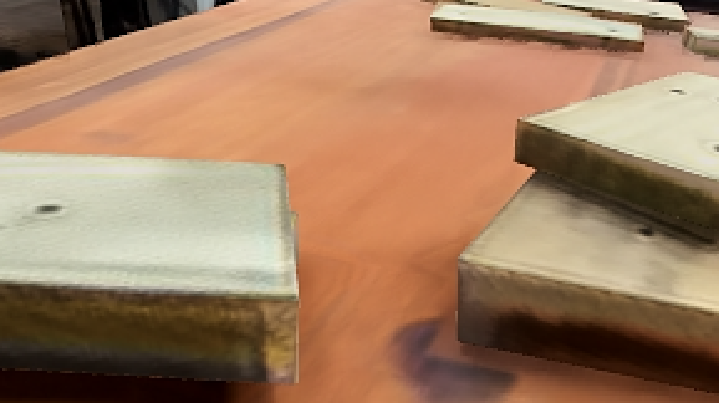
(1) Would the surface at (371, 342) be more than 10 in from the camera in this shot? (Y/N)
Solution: N
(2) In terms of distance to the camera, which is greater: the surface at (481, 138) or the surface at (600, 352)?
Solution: The surface at (481, 138)
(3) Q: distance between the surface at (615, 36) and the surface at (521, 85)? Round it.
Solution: About 3 in
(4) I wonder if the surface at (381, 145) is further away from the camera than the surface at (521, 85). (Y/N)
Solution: N
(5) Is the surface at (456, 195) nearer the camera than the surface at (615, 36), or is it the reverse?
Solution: The surface at (456, 195)
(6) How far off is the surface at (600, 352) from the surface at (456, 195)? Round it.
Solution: About 3 in
